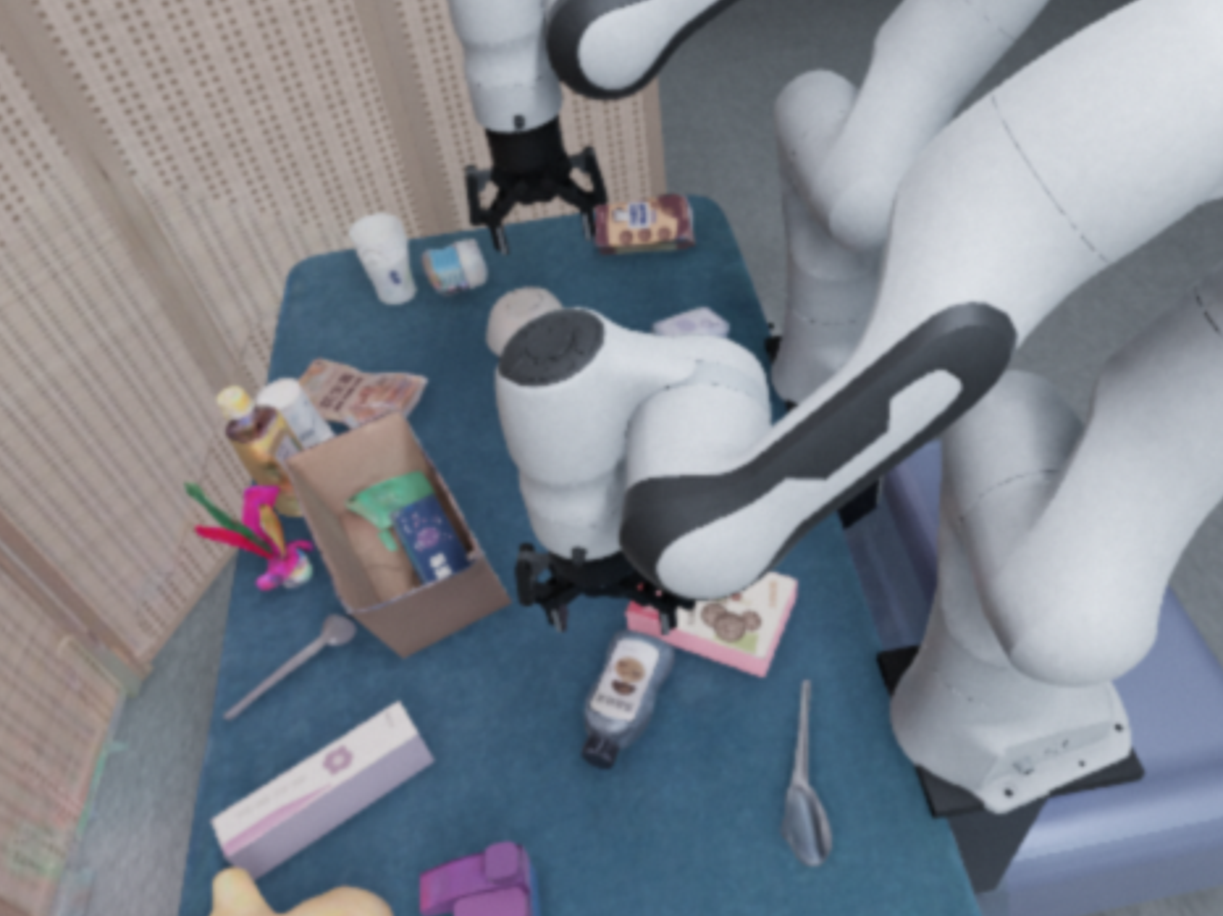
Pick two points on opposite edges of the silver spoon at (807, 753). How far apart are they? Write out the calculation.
Physical span ≈ 18.4 cm
Endpoints: (807, 680), (807, 865)
Apparent span = 865 − 680 = 185 px
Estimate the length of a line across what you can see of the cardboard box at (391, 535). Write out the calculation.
Physical span ≈ 27.6 cm
Endpoints: (339, 433), (444, 637)
Apparent span = √((444 − 339)² + (637 − 433)²) = 229 px
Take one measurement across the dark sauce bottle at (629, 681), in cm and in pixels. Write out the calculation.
Physical span ≈ 11.6 cm
Endpoints: (606, 737), (649, 635)
Apparent span = √((649 − 606)² + (737 − 635)²) = 111 px
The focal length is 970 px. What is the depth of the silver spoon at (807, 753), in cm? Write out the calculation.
Depth = focal length × physical span / apparent span = 970 × 18.4 / 185 = 96.5 cm
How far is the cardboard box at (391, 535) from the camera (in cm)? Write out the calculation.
Depth = focal length × physical span / apparent span = 970 × 27.6 / 229 = 116.9 cm
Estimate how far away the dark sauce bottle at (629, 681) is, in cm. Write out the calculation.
Depth = focal length × physical span / apparent span = 970 × 11.6 / 111 = 101.4 cm
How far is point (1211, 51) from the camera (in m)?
0.426
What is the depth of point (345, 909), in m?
0.827
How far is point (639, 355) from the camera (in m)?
0.602
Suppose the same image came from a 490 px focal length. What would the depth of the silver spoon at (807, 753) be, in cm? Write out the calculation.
Depth = focal length × physical span / apparent span = 490 × 18.4 / 185 = 48.7 cm
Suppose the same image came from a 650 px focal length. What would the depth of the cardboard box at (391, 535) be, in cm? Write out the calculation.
Depth = focal length × physical span / apparent span = 650 × 27.6 / 229 = 78.3 cm
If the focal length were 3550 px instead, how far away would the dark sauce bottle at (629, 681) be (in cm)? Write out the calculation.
Depth = focal length × physical span / apparent span = 3550 × 11.6 / 111 = 371.0 cm
